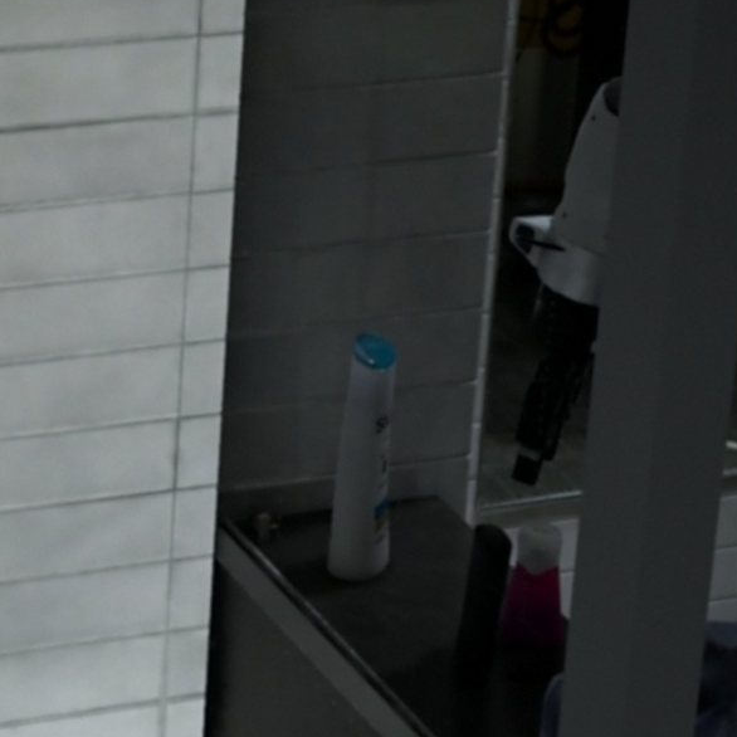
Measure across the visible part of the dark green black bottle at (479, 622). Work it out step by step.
Actual span ≈ 14.0 cm
Endpoints: (469, 686), (495, 524)
Apparent span = √((495 − 469)² + (686 − 524)²) = 164 px
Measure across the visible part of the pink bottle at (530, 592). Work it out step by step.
Actual span ≈ 10.7 cm
Endpoints: (530, 644), (532, 522)
Apparent span = √((532 − 530)² + (644 − 522)²) = 122 px
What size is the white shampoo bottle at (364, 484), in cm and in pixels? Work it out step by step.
Actual span ≈ 22.0 cm
Endpoints: (356, 580), (379, 334)
Apparent span = √((379 − 356)² + (580 − 334)²) = 247 px
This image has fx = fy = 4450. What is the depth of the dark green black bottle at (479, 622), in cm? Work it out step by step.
Depth = focal length × actual span / apparent span = 4450 × 14.0 / 164 = 379.9 cm
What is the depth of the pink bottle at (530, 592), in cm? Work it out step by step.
Depth = focal length × actual span / apparent span = 4450 × 10.7 / 122 = 390.3 cm
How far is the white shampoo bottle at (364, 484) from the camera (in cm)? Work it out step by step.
Depth = focal length × actual span / apparent span = 4450 × 22.0 / 247 = 396.4 cm
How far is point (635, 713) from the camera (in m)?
3.17
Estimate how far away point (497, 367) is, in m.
5.41
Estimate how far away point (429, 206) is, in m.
3.96
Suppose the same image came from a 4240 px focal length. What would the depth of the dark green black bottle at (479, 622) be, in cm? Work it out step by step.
Depth = focal length × actual span / apparent span = 4240 × 14.0 / 164 = 362.0 cm
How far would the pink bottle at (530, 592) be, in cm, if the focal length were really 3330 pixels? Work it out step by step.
Depth = focal length × actual span / apparent span = 3330 × 10.7 / 122 = 292.1 cm
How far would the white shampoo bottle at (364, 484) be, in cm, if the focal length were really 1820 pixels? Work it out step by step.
Depth = focal length × actual span / apparent span = 1820 × 22.0 / 247 = 162.1 cm
